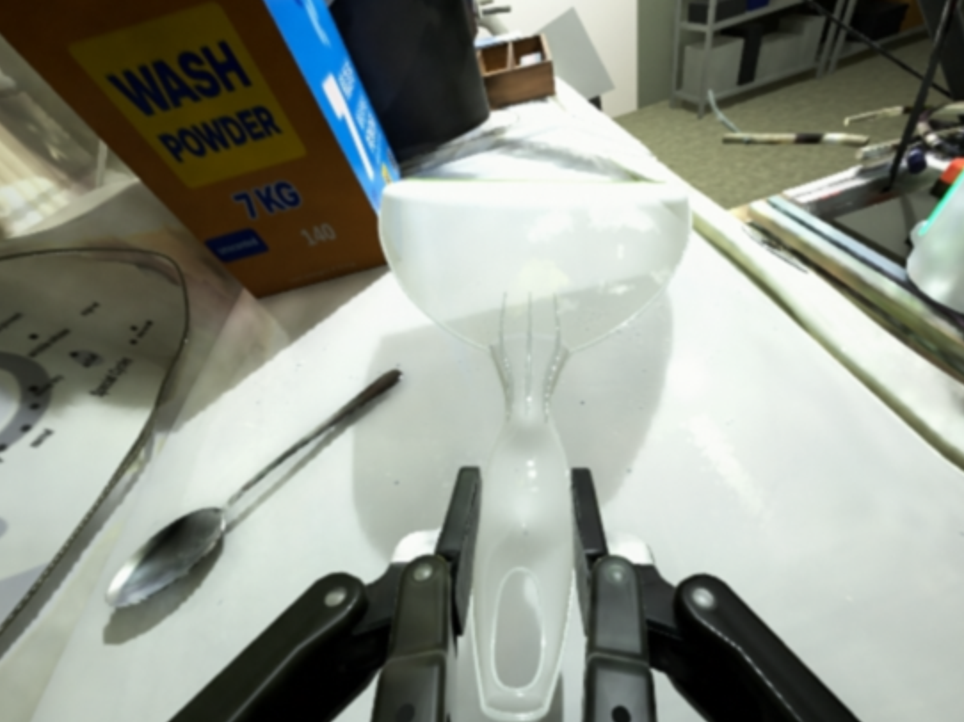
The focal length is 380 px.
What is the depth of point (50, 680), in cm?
18.6
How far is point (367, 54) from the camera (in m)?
0.48
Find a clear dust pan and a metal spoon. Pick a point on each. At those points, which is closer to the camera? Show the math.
Clear dust pan: at (607, 265), depth ≈ 16.0 cm
Metal spoon: at (184, 555), depth ≈ 21.4 cm
Depths: 16.0 < 21.4
Closer: clear dust pan
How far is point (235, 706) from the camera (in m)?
0.07
